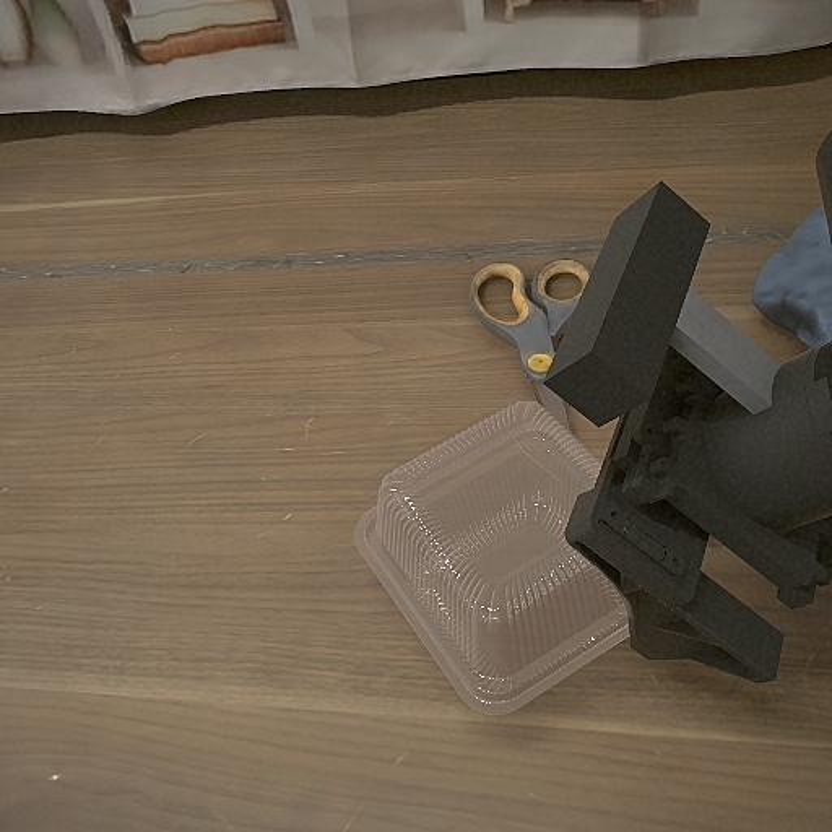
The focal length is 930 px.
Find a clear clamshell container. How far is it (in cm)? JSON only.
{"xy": [465, 571], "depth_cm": 39.2}
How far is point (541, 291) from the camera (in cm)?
62.3
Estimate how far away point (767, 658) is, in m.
0.350
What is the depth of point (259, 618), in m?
0.495
